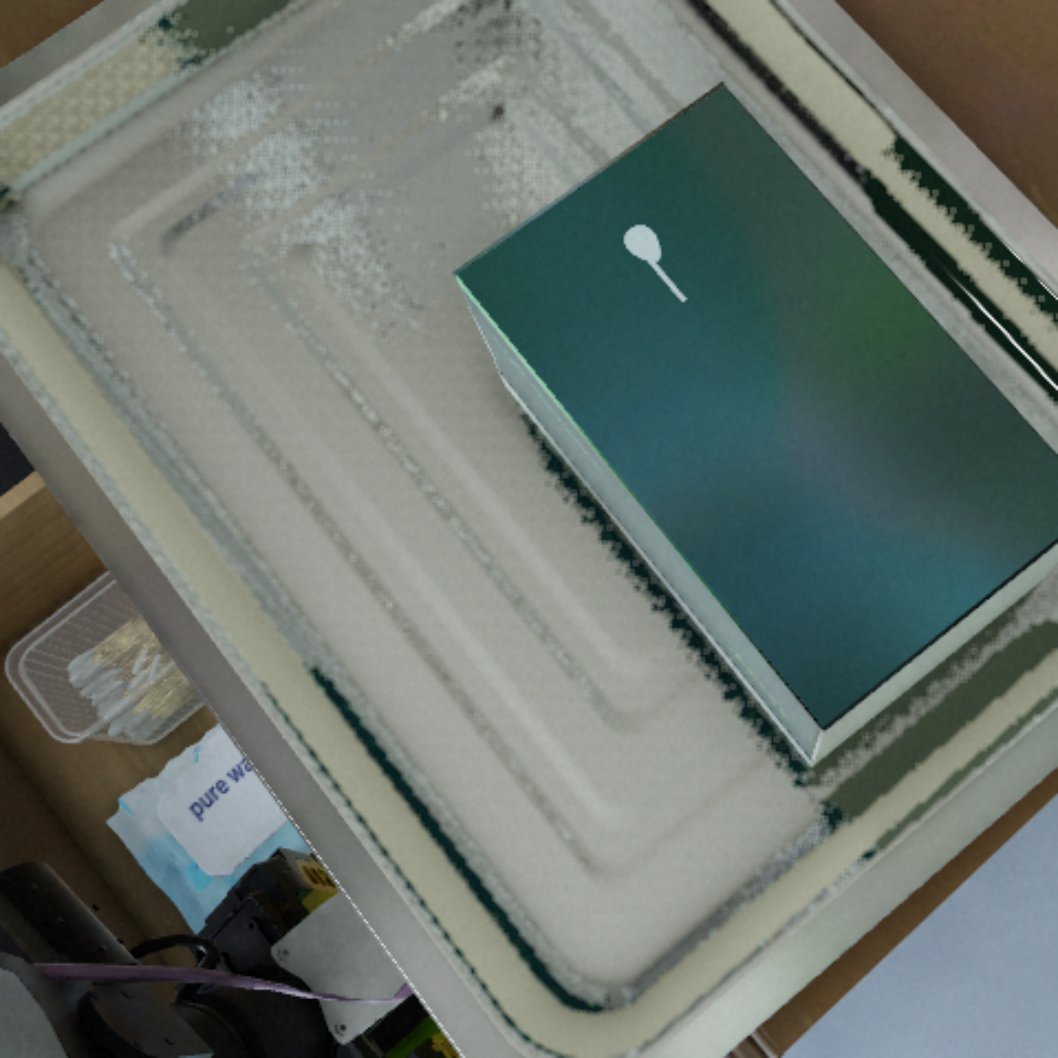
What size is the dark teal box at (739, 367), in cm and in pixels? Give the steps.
Physical size ≈ 14.6 cm
Opposite edges: (586, 178), (963, 643)
Apparent size = √((963 − 586)² + (643 − 178)²) = 599 px
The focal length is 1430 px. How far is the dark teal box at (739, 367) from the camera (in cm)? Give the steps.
Depth = focal length × physical size ÷ apparent size = 1430 × 14.6 ÷ 599 = 34.9 cm
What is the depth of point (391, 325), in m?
0.429
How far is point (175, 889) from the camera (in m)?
0.752
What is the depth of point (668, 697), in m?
0.399
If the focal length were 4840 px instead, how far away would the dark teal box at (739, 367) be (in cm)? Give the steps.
Depth = focal length × physical size ÷ apparent size = 4840 × 14.6 ÷ 599 = 118.0 cm
